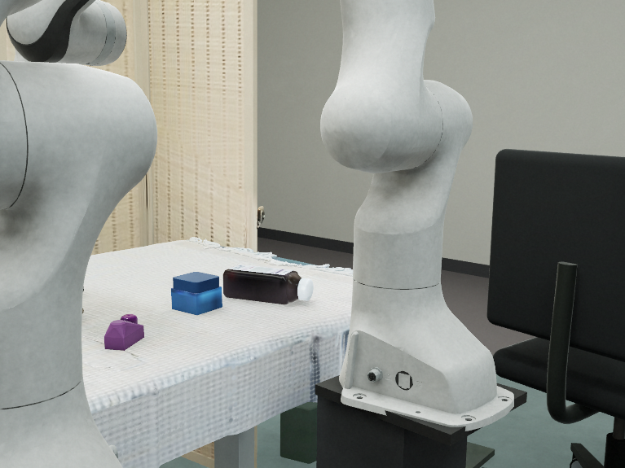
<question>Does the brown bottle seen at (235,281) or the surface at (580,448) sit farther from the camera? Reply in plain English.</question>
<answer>Of the brown bottle seen at (235,281) and the surface at (580,448), the one sitting further away is the surface at (580,448).</answer>
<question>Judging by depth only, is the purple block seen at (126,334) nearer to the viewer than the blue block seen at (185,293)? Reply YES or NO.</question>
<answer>YES</answer>
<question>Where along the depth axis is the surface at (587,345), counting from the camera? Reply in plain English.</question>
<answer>The surface at (587,345) is at a depth of 158 cm.</answer>
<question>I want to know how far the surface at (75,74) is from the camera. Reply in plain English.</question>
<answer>The surface at (75,74) sits 56 cm from the camera.</answer>
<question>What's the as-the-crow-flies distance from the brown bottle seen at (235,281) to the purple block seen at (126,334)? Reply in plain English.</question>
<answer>The Euclidean distance from the brown bottle seen at (235,281) to the purple block seen at (126,334) measures 30 cm.</answer>
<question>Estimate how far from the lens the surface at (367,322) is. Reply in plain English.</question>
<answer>Judging by eye, the surface at (367,322) is 91 cm from the camera.</answer>
